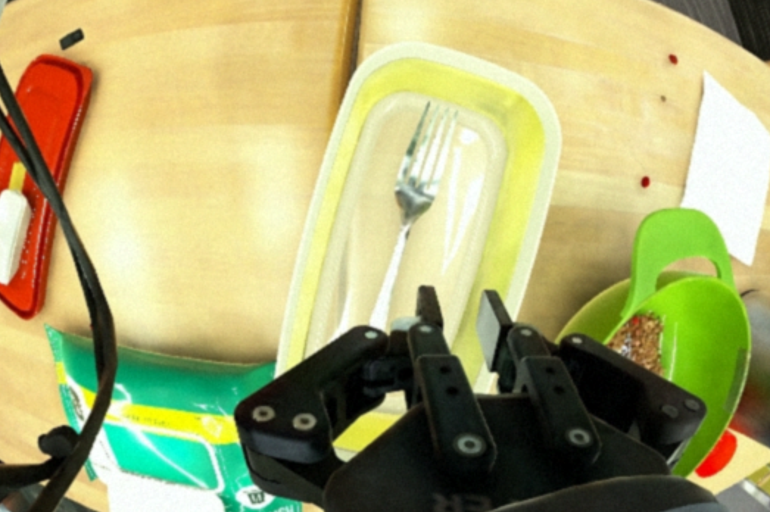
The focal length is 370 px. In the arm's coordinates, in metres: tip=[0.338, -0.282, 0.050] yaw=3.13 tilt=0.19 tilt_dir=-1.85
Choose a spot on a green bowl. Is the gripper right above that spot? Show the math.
Green bowl: at (720, 350)
Spot straight below the gripper: (429, 275)
Offset right in the image ≈ 0.238 m
Offset up in the image ≈ -0.043 m
Image right, in the arm's axes = (cos(yaw), sin(yaw)) = (cos(3.13), sin(3.13)) = (-1.000, 0.012)
Image up, in the arm's axes = (-sin(yaw), cos(yaw)) = (-0.012, -1.000)
Move = offset right × image right + offset up × image up = 0.238 × (-1.000, 0.012) + (-0.043) × (-0.012, -1.000) = (-0.237, 0.046) m
New position = tip + move = (0.338, -0.282) + (-0.237, 0.046) = (0.101, -0.236) m
Length of the move = √((-0.237)² + 0.046²) = 0.241 m
Lined up (within 0.02 m)? 0.241 ≥ 0.02, so no
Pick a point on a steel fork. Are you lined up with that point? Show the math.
Steel fork: at (408, 200)
Spot straight below the gripper: (429, 275)
Offset right in the image ≈ -0.019 m
Offset up in the image ≈ 0.049 m
Image right, in the arm's axes = (cos(yaw), sin(yaw)) = (cos(3.13), sin(3.13)) = (-1.000, 0.012)
Image up, in the arm's axes = (-sin(yaw), cos(yaw)) = (-0.012, -1.000)
Move = offset right × image right + offset up × image up = -0.019 × (-1.000, 0.012) + 0.049 × (-0.012, -1.000) = (0.018, -0.049) m
New position = tip + move = (0.338, -0.282) + (0.018, -0.049) = (0.356, -0.331) m
Length of the move = √(0.018² + (-0.049)²) = 0.052 m
Lined up (within 0.02 m)? 0.052 ≥ 0.02, so no
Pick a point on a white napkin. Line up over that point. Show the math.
White napkin: at (735, 190)
Spot straight below the gripper: (429, 275)
Offset right in the image ≈ 0.309 m
Offset up in the image ≈ 0.098 m
Image right, in the arm's axes = (cos(yaw), sin(yaw)) = (cos(3.13), sin(3.13)) = (-1.000, 0.012)
Image up, in the arm's axes = (-sin(yaw), cos(yaw)) = (-0.012, -1.000)
Move = offset right × image right + offset up × image up = 0.309 × (-1.000, 0.012) + 0.098 × (-0.012, -1.000) = (-0.310, -0.094) m
New position = tip + move = (0.338, -0.282) + (-0.310, -0.094) = (0.028, -0.376) m
Length of the move = √((-0.310)² + (-0.094)²) = 0.324 m
Lined up before the move (within 0.02 m)? 0.324 ≥ 0.02, so no
